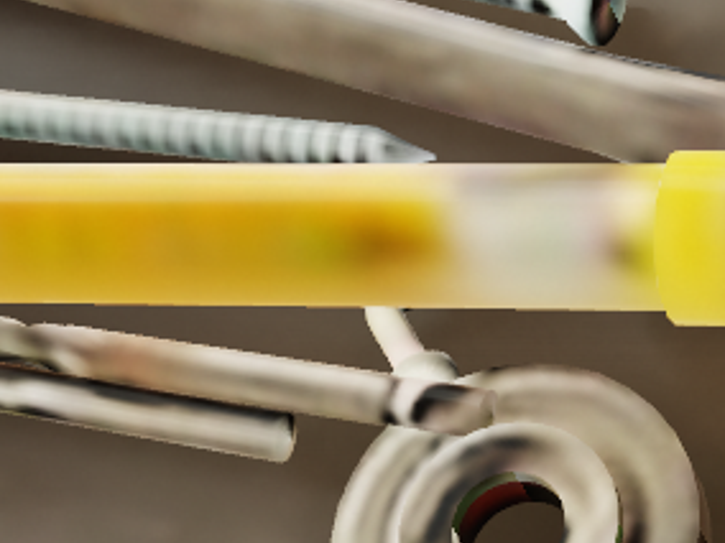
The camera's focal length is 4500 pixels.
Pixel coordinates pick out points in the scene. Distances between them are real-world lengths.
[request] Distance from point (134,427) to point (532,182)?
[reply] Approx. 4.4 cm
[request] what is distance of point (690,202) to the camera
[reply] Approx. 37.3 cm
[request] What's the distance from my viewpoint to point (476,189)?
[reply] Approx. 38.1 cm
[request] How long would a straight line from point (690,202) to point (476,189) be?
[reply] Approx. 1.9 cm
[request] What is the depth value of point (131,6)?
[reply] Approx. 41.6 cm
[request] Range to point (343,36)?
[reply] Approx. 40.6 cm
[request] How far away from the viewer does point (134,427) sit?
[reply] Approx. 39.8 cm
